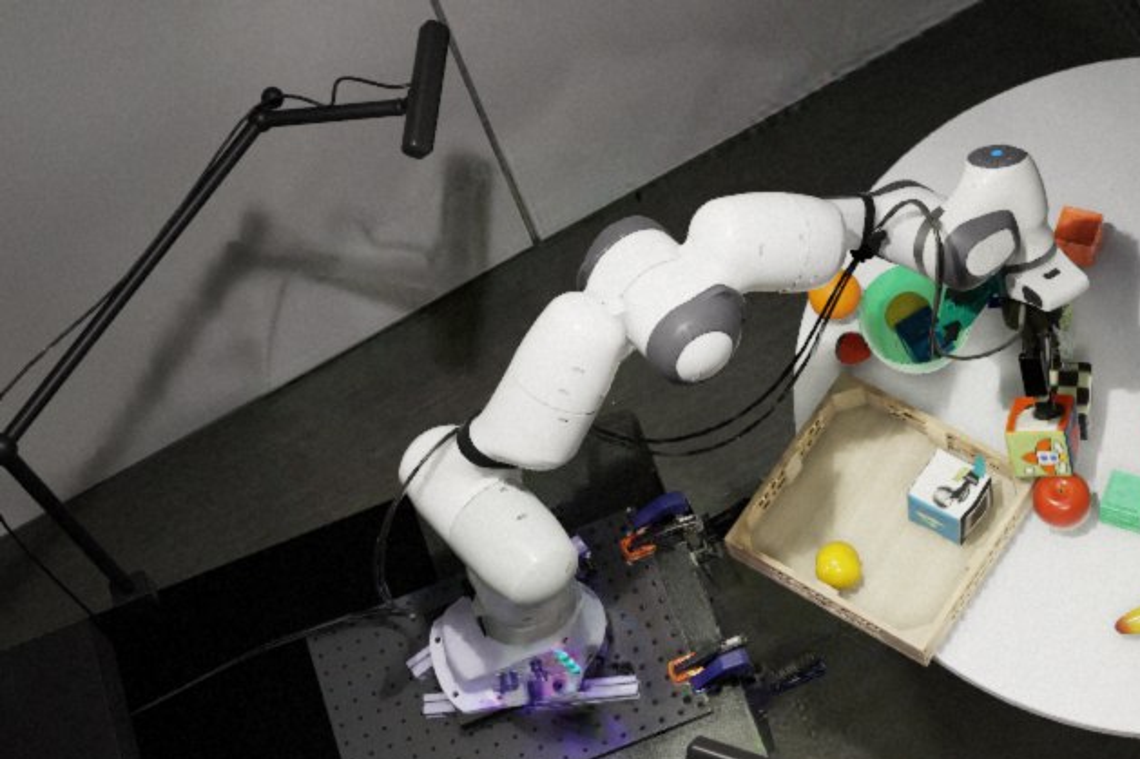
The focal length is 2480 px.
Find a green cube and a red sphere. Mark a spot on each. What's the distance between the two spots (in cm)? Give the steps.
Green cube: at (1128, 502), depth ≈ 311.6 cm
Red sphere: at (1070, 495), depth ≈ 310.8 cm
Difference across the image ≈ 7.5 cm
Depth difference = 311.6 − 310.8 = 0.8 cm
Straight-line distance = √(difference across the image² + depth difference²) = √(7.5² + 0.8²) = 7.5 cm
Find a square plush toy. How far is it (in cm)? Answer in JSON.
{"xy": [1026, 450], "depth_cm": 310.0}
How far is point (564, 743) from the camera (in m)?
3.070
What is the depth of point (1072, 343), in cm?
318.1
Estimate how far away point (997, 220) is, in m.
2.871
